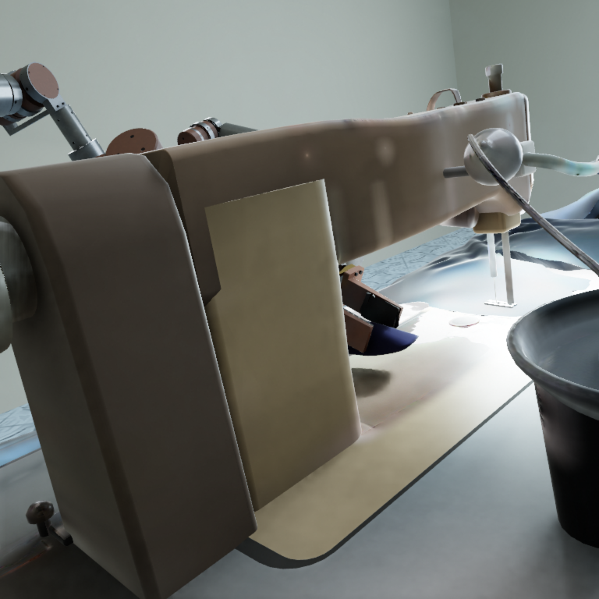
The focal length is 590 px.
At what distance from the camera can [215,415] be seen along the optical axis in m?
0.312

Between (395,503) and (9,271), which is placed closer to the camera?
(9,271)

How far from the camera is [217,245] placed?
12.55 inches

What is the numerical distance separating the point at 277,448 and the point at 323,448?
0.136 ft

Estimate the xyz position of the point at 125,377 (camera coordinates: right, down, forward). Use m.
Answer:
(-0.081, 0.036, 0.276)

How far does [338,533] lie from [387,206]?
21.9cm

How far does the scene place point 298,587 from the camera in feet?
0.937

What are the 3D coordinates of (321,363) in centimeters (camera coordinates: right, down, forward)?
(1.4, 4.1, 38.2)

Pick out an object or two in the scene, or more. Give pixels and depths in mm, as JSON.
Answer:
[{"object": "screw", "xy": [496, 71], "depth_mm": 545}, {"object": "machine lamp", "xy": [533, 160], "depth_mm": 524}]

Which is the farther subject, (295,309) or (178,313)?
(295,309)

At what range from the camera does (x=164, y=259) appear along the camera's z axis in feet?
0.951

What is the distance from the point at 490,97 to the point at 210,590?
0.463 metres

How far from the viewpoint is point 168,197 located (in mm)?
295

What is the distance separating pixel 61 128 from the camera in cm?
132.2

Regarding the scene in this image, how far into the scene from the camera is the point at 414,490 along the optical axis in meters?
0.345

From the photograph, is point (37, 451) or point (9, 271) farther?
point (37, 451)

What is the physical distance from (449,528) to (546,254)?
50.8 cm

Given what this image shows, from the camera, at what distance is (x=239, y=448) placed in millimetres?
340
